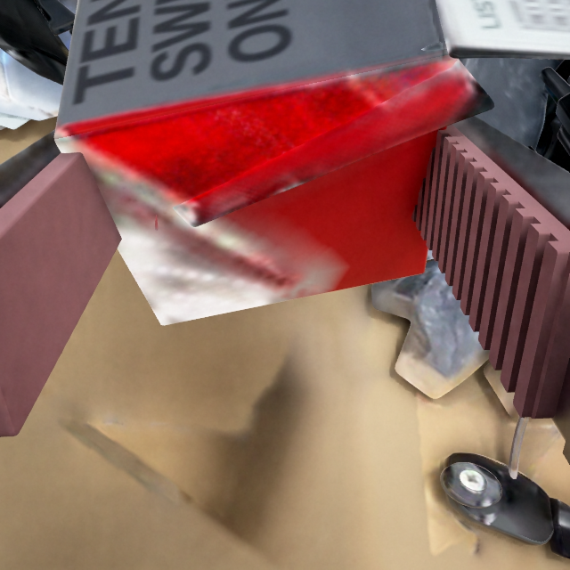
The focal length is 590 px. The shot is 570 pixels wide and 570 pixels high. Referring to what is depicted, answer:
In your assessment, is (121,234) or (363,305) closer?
(121,234)

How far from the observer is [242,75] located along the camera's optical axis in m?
0.081

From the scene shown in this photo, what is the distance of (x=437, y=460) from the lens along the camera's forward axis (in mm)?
237

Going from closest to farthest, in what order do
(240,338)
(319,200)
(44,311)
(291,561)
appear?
(44,311) < (319,200) < (291,561) < (240,338)

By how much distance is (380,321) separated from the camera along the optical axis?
0.829ft

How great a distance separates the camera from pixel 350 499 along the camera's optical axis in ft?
0.761

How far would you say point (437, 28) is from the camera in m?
0.079

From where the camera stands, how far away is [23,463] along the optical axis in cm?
23.4

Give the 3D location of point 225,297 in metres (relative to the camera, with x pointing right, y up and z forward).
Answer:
(-0.013, -0.003, 0.128)

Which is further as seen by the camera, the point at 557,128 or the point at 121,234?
the point at 557,128

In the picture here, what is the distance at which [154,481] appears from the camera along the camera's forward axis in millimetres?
233

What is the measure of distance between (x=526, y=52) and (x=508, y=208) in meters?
0.027

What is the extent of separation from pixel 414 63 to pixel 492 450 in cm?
19.9

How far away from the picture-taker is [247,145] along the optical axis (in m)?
0.087

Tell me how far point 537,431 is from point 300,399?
98mm

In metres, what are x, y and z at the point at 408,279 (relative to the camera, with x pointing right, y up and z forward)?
(0.051, 0.002, 0.243)

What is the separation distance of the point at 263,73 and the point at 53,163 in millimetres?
31

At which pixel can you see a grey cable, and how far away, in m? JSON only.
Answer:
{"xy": [515, 468], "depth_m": 0.228}
